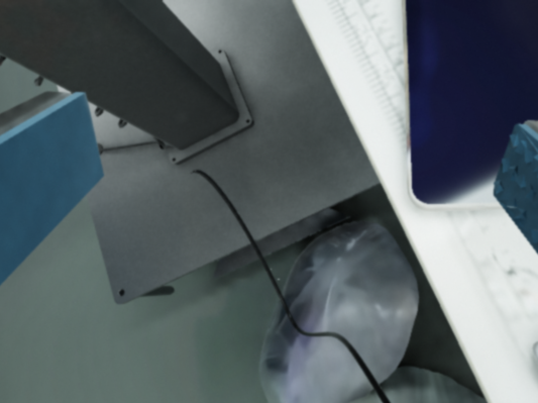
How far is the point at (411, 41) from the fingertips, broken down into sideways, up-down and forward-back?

5 centimeters right, 0 centimeters up and 11 centimeters forward.

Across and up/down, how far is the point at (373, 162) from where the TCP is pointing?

That's 3 centimeters right and 5 centimeters down.

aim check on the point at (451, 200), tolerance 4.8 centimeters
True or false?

False

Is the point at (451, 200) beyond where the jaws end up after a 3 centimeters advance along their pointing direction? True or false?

True

